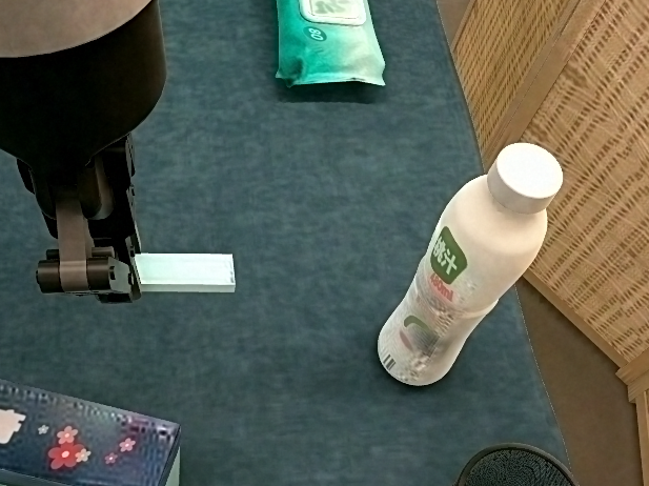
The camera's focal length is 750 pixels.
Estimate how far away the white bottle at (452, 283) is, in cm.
51.7
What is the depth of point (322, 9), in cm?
72.3
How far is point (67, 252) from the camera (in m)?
0.263
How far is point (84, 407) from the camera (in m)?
0.425
